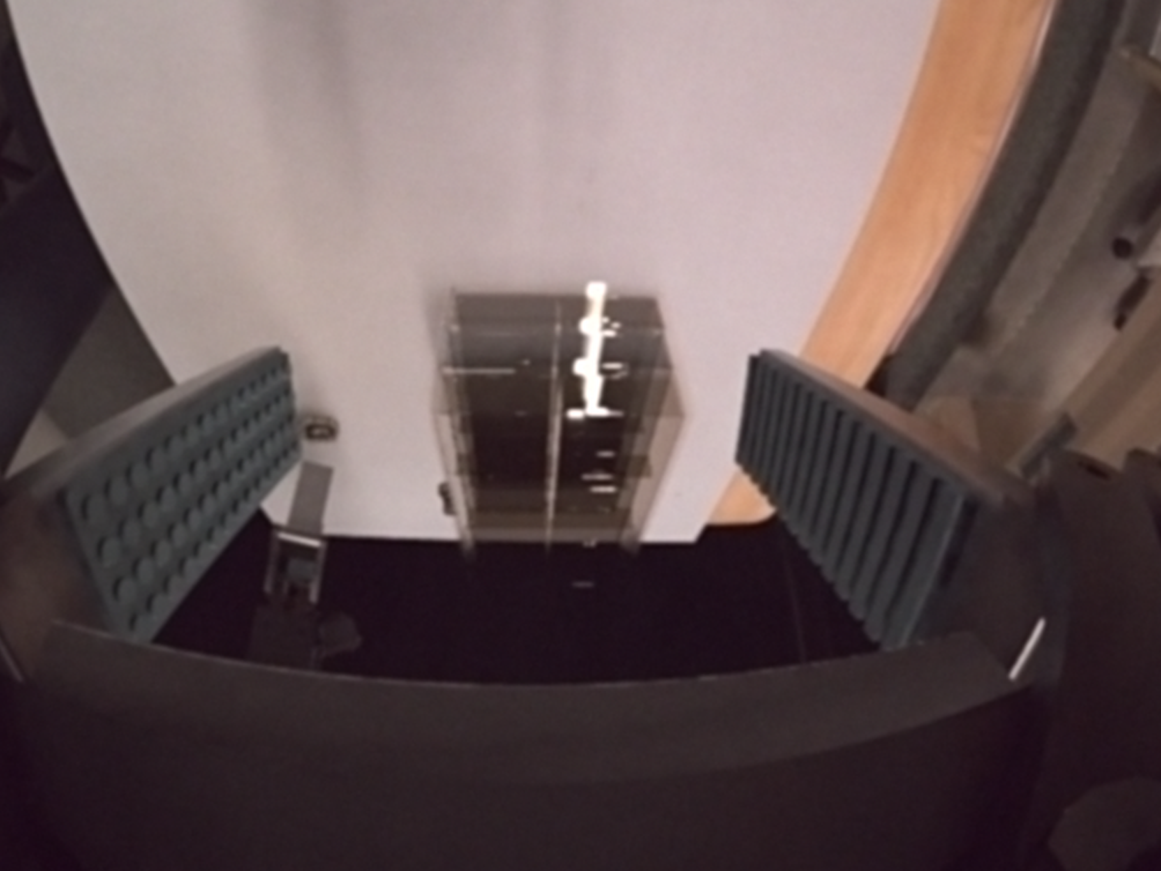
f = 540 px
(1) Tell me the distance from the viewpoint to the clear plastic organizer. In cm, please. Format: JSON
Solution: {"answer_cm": 25.8}
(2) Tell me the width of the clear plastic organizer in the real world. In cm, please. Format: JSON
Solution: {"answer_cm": 13.1}
